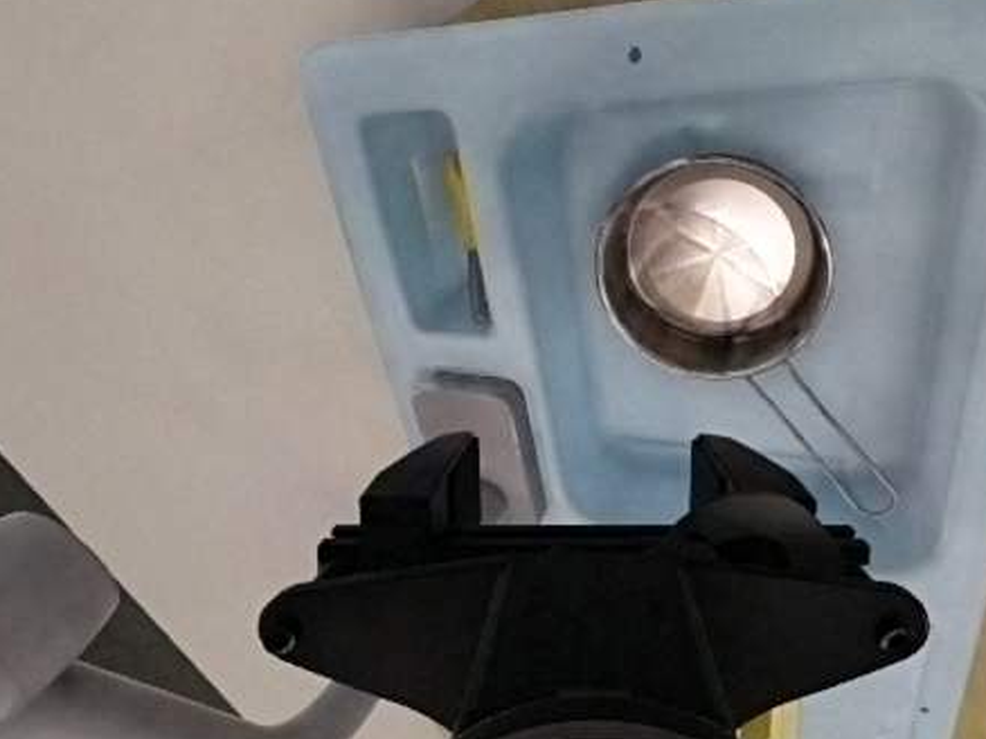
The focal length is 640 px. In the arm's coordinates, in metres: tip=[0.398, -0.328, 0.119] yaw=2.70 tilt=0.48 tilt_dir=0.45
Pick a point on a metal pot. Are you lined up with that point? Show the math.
Metal pot: at (689, 235)
Spot straight below the gripper: (699, 254)
Offset right in the picture ≈ -0.005 m
Offset up in the picture ≈ 0.009 m
Picture right, in the arm's axes = (cos(yaw), sin(yaw)) = (cos(2.70), sin(2.70)) = (-0.904, 0.427)
Picture up, in the arm's axes = (-sin(yaw), cos(yaw)) = (-0.427, -0.904)
Move = offset right × picture right + offset up × picture up = -0.005 × (-0.904, 0.427) + 0.009 × (-0.427, -0.904) = (0.001, -0.010) m
Target = tip + move = (0.398, -0.328) + (0.001, -0.010) = (0.399, -0.338) m
Length of the move = √(0.001² + (-0.010)²) = 0.010 m
Lined up (within 0.02 m)? 0.010 < 0.02, so yes
